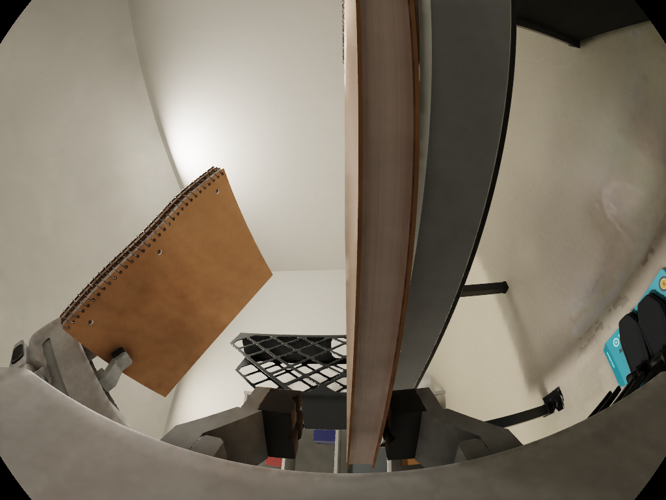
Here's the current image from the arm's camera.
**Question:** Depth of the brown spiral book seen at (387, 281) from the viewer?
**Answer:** About 4.2 centimetres.

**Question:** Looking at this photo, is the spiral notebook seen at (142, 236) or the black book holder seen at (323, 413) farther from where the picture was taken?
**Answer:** The black book holder.

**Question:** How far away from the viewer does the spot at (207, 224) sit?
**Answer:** About 31.0 centimetres.

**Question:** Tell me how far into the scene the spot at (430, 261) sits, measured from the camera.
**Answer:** About 8.7 centimetres.

